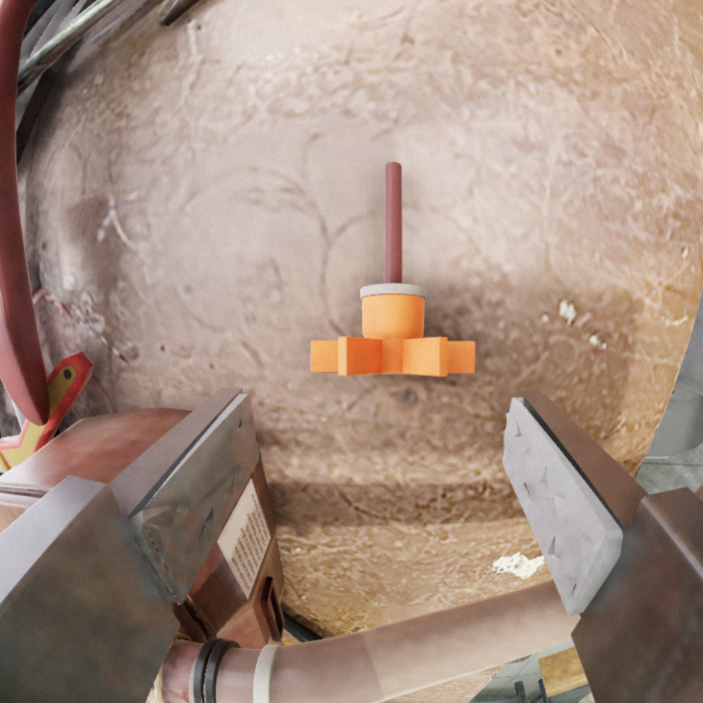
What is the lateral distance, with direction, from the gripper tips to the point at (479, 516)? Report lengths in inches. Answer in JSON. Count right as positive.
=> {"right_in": 1.2}
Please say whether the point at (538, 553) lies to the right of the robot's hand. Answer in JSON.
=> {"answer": true}
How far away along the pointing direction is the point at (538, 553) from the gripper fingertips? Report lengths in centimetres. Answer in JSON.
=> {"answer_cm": 2.6}
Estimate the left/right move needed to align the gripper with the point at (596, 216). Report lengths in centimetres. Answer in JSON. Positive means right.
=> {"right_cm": 5.4}
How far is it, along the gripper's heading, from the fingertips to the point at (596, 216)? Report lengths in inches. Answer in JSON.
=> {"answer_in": 1.0}
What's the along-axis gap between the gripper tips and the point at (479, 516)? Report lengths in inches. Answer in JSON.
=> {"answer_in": 1.0}
